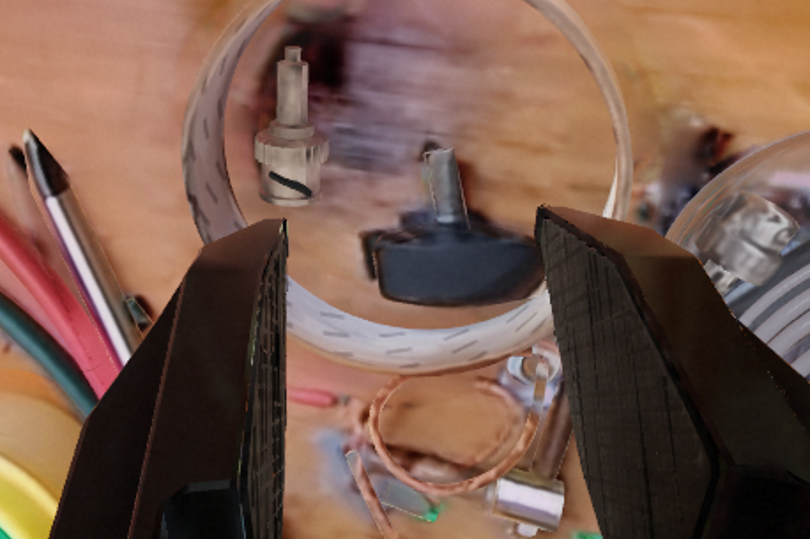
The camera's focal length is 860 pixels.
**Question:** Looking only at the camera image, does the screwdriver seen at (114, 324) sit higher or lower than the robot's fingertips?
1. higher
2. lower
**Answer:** 2

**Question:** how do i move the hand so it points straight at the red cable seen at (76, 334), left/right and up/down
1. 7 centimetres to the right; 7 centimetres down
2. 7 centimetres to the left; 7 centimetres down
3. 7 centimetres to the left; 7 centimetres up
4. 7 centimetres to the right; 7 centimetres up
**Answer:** 2

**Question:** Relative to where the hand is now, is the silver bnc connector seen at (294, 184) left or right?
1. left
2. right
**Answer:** 1

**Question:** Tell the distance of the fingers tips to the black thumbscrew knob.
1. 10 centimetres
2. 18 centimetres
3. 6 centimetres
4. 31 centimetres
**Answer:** 3

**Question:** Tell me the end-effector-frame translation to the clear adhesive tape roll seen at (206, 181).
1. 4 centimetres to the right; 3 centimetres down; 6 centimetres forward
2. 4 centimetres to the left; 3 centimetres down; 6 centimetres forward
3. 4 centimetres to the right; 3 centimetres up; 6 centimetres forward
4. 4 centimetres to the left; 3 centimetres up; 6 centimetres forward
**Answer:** 2

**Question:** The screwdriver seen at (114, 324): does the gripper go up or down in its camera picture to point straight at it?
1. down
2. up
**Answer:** 1

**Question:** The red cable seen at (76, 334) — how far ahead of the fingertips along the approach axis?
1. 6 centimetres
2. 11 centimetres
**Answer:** 1

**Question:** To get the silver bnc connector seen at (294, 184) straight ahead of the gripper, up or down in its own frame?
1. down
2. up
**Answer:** 1

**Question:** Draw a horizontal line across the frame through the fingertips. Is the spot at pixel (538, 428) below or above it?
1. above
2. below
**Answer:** 2

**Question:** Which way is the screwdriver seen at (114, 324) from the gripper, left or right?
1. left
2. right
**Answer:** 1

